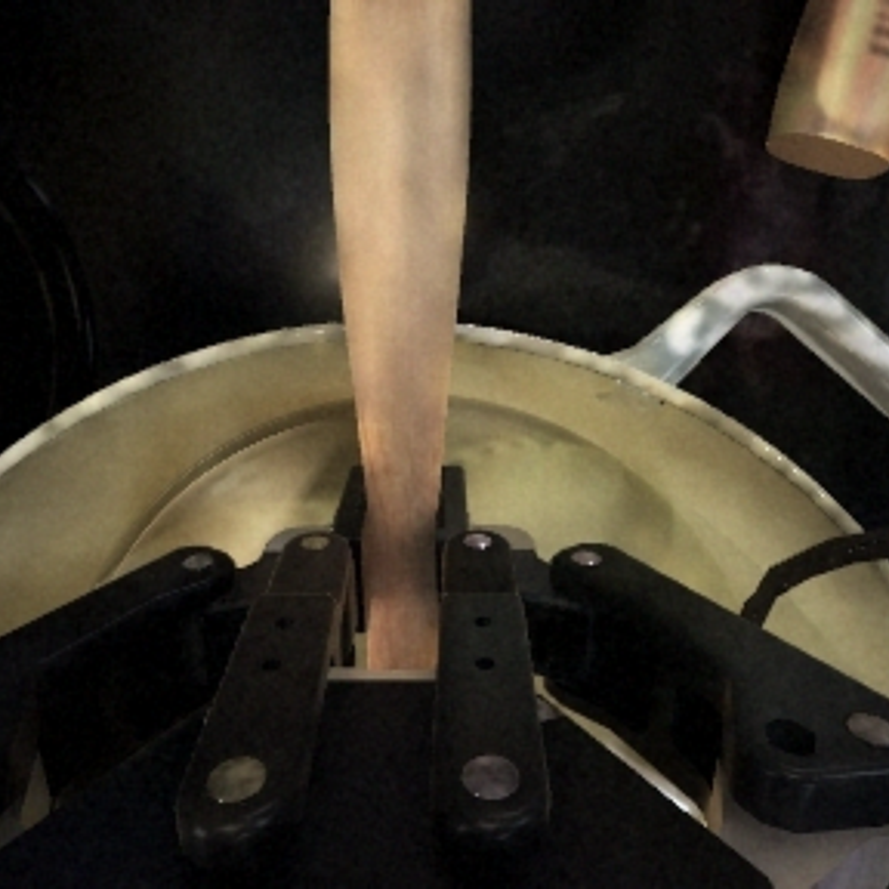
Before approaching the pan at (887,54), the arm must first move 5.0 in to the right and 4.1 in up.
The pan appears at a camera distance of 7.6 in.
